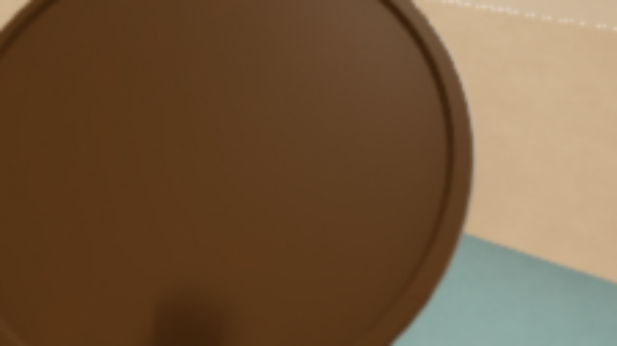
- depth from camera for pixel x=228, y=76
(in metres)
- 0.118 m
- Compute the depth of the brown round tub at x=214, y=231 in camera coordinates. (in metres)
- 0.103 m
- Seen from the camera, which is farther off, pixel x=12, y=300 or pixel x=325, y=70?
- pixel x=325, y=70
